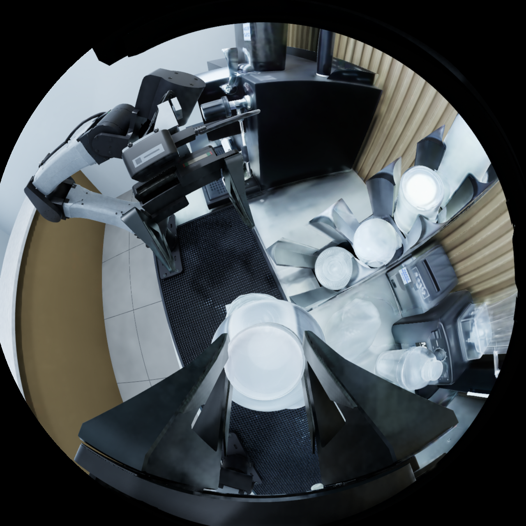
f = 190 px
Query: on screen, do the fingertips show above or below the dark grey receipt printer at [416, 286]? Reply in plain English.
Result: In the 2D image, the fingertips are below the dark grey receipt printer at [416, 286].
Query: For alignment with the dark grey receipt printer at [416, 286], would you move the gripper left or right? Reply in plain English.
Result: The side of the gripper that the dark grey receipt printer at [416, 286] is on is the right.
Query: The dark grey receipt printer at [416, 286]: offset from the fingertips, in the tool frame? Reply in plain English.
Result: In the end effector's frame, the offset from the fingertips to the dark grey receipt printer at [416, 286] is 14.5in to the right, 4.1in down and 8.9in forward.
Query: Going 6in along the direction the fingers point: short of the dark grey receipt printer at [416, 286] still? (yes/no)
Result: Yes.
